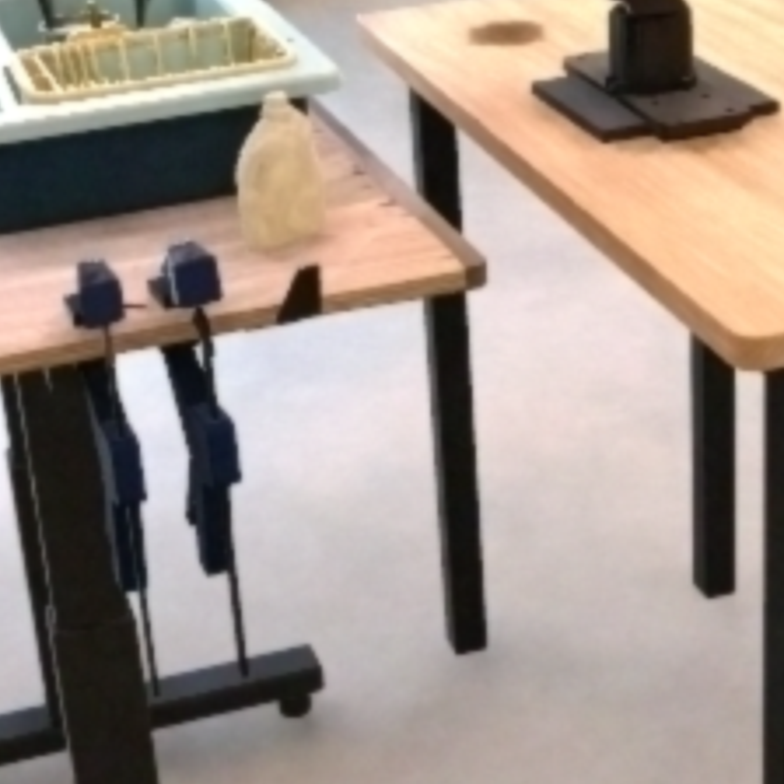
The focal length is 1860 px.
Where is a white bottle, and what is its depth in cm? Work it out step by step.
Pixel: (285, 208)
Endpoints: (281, 91), (281, 245)
Apparent size = 245 - 91 = 154 px
Actual size ~ 9.6 cm
Distance from the camera = focal length * actual size / apparent size = 1860 * 9.6 / 154 = 115.9 cm
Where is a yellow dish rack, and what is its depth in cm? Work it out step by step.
Pixel: (40, 92)
Endpoints: (17, 81), (282, 38)
Apparent size = sqrt((282 - 17)**2 + (81 - 38)**2) = 268 px
Actual size ~ 18.4 cm
Distance from the camera = focal length * actual size / apparent size = 1860 * 18.4 / 268 = 127.7 cm
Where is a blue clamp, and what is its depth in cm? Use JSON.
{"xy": [176, 281], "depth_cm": 103.7}
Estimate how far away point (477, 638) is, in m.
1.95
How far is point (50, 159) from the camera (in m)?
1.21
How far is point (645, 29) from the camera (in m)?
1.36
